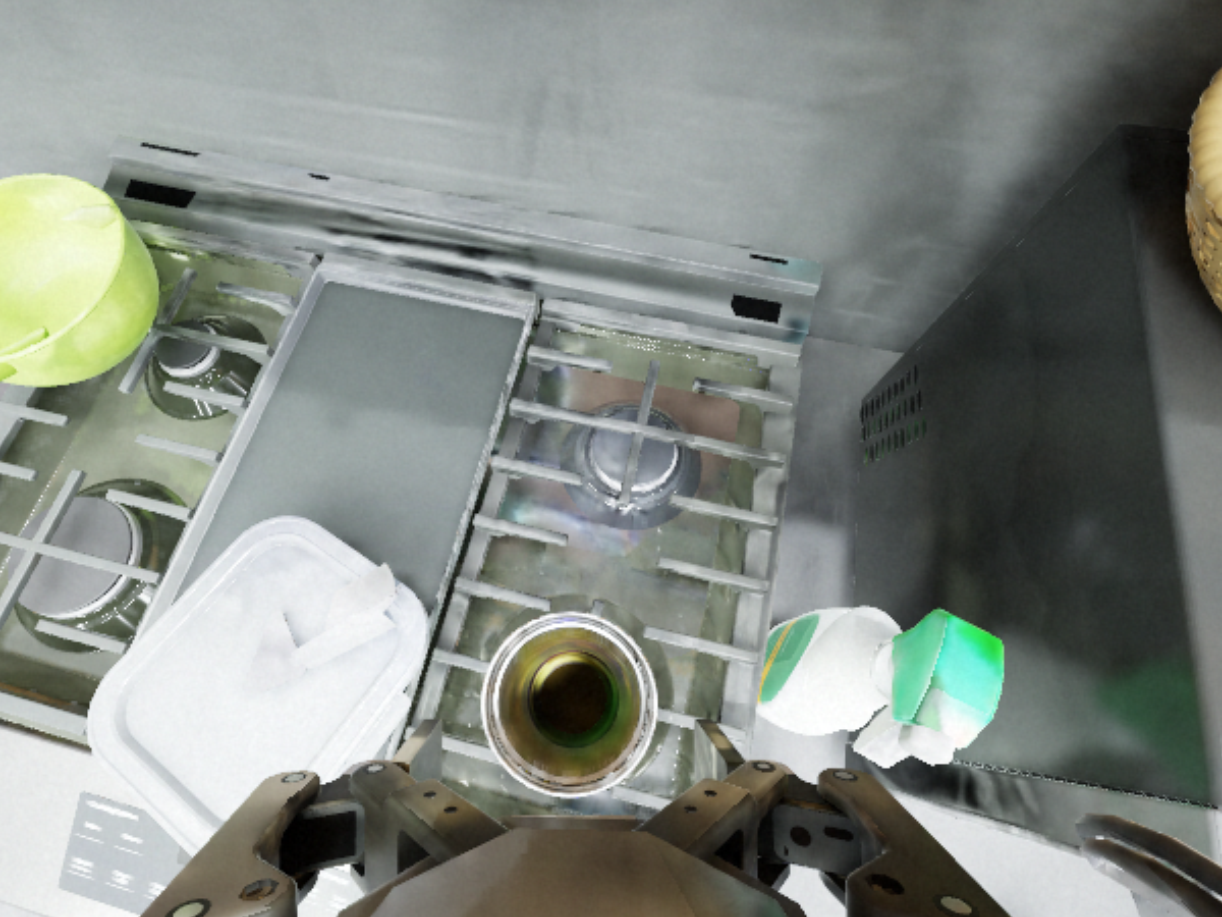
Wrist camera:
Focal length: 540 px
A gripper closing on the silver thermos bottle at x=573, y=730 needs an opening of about 7.4 centimetres.
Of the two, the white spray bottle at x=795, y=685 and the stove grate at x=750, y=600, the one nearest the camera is the white spray bottle.
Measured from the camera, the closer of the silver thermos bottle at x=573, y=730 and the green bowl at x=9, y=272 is the silver thermos bottle.
